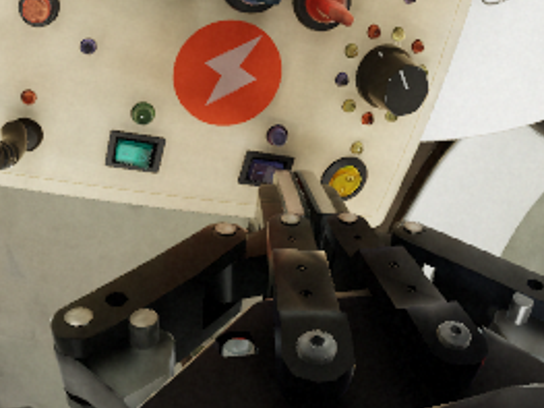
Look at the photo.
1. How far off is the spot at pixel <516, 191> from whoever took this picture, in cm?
88.3 cm.
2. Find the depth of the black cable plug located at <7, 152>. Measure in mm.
124 mm.
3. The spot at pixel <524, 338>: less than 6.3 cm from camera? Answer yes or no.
No.
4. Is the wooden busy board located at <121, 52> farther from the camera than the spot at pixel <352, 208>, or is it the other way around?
The spot at pixel <352, 208>.
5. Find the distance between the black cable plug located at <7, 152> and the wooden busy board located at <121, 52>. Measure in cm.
5.2 cm.
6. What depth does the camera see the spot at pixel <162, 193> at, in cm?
18.0 cm.
